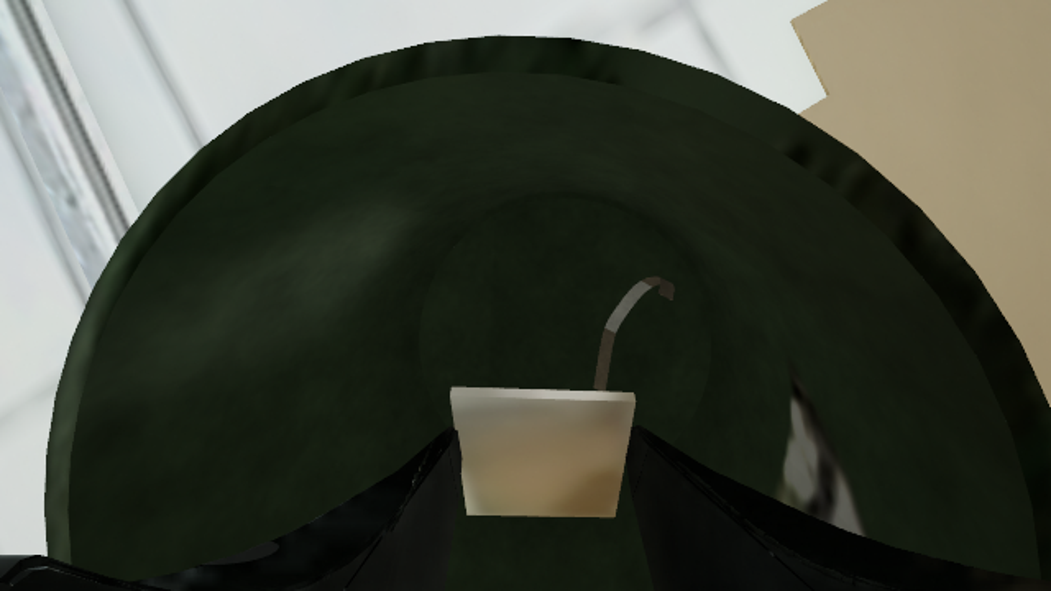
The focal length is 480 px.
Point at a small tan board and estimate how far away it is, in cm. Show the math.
Position in the image: (562, 444)
Opposite edges: (461, 450), (625, 454)
Span in the image = √((625 − 461)² + (454 − 450)²) = 164 px
Real span ≈ 4.5 cm
Distance from the camera = focal length × real span ÷ span in the image = 480 × 4.5 ÷ 164 = 13.2 cm
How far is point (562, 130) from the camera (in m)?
0.149
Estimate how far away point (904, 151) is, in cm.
24.3
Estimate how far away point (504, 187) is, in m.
0.242
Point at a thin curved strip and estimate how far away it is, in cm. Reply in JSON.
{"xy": [613, 320], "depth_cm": 26.7}
